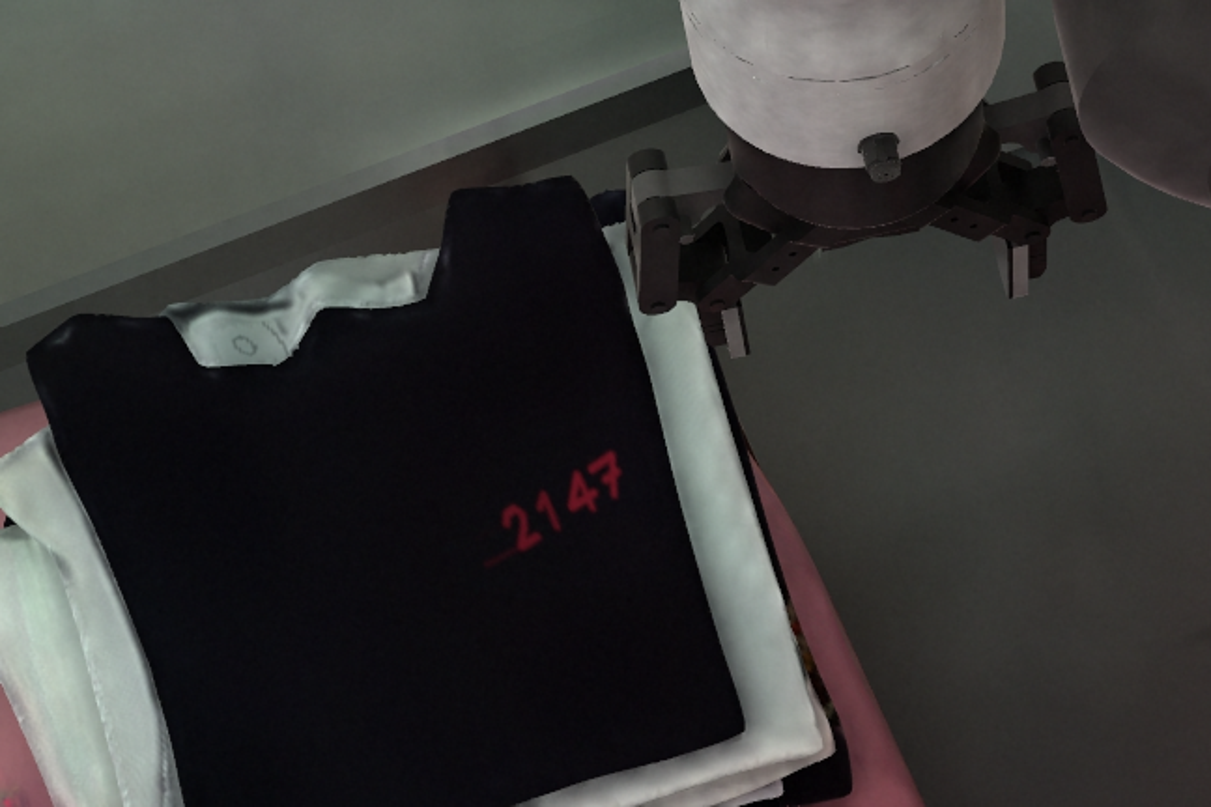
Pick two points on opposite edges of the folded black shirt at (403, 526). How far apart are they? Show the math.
Actual span ≈ 21.3 cm
Opposite edges: (130, 616), (664, 441)
Apparent span = √((664 - 130)² + (616 - 441)²) = 562 px
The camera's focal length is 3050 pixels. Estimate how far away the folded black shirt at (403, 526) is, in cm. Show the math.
Distance from the camera = focal length × actual span / apparent span = 3050 × 21.3 / 562 = 115.6 cm
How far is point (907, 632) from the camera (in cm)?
187.8
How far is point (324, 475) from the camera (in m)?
1.171
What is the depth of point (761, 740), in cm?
114.8
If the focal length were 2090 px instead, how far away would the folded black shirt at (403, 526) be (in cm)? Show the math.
Distance from the camera = focal length × actual span / apparent span = 2090 × 21.3 / 562 = 79.2 cm
